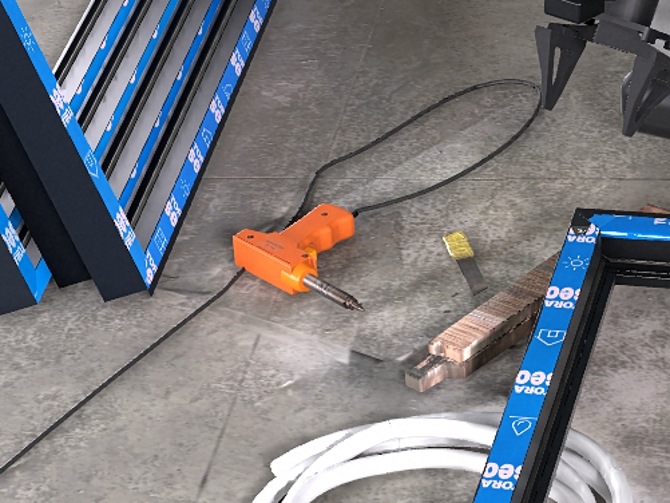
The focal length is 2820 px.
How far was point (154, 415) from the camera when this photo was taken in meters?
2.553

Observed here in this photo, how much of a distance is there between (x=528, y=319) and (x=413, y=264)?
18.1cm

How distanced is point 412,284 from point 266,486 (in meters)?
0.375

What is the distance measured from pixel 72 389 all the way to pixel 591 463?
50.7cm

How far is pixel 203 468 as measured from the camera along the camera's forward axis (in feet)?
8.105

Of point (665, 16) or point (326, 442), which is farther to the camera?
point (665, 16)

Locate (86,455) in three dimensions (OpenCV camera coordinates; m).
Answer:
(-0.221, 0.181, 2.505)

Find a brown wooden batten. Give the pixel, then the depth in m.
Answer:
(475, 343), 2.559 m

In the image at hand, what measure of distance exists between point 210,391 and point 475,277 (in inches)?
11.83

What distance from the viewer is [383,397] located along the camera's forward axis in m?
2.545

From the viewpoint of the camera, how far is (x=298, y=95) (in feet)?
10.149

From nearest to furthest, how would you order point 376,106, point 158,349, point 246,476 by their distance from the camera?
point 246,476
point 158,349
point 376,106

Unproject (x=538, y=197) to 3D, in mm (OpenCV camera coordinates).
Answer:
(205, -55, 2846)

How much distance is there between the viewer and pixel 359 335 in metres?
2.644

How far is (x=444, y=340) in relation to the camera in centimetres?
256.4

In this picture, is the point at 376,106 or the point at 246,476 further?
the point at 376,106

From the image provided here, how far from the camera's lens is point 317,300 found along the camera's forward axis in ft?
8.878

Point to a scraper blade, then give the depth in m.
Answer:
[468, 268], 2.730 m

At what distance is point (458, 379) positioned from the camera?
2.562 metres
